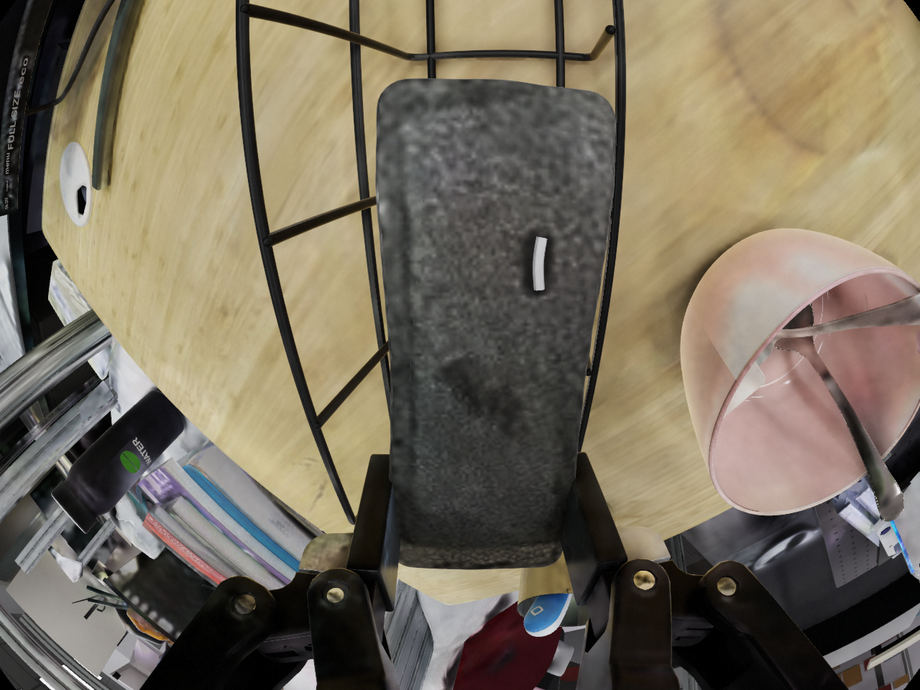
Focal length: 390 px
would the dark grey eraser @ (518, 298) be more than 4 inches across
no
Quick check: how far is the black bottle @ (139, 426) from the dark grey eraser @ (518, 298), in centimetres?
approximately 54.8 centimetres
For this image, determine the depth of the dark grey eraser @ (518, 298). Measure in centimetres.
approximately 7.6 centimetres
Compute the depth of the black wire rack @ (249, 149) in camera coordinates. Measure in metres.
approximately 0.082 metres
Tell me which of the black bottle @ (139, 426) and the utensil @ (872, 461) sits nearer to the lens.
the utensil
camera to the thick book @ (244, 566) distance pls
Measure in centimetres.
approximately 44.2 centimetres
